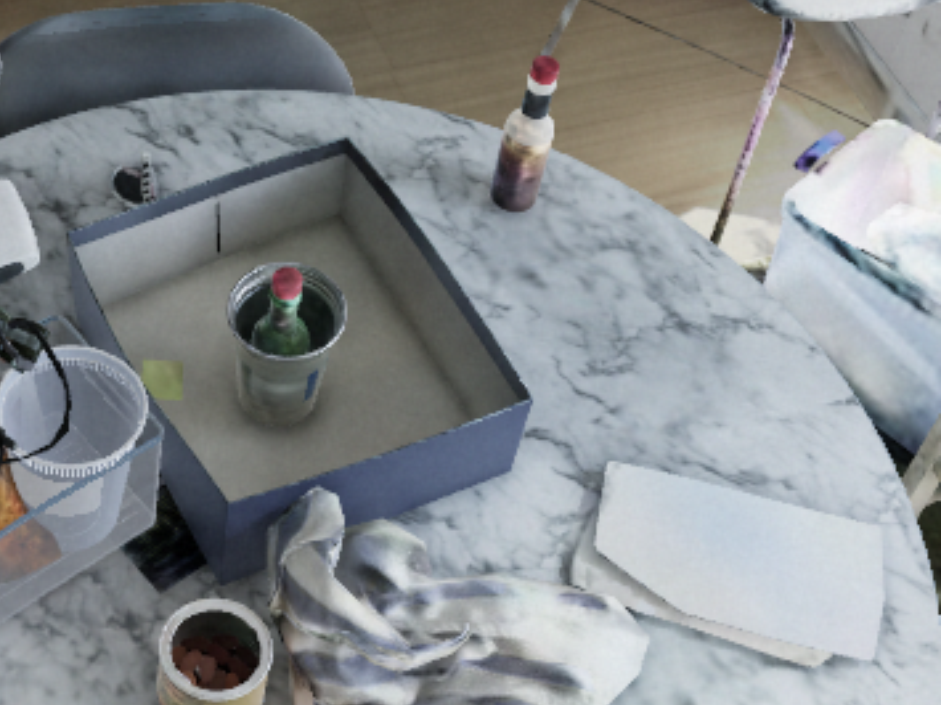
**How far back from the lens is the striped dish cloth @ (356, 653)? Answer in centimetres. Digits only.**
152

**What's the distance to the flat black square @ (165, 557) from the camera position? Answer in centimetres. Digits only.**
162

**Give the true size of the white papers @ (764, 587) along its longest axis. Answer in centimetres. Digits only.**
26

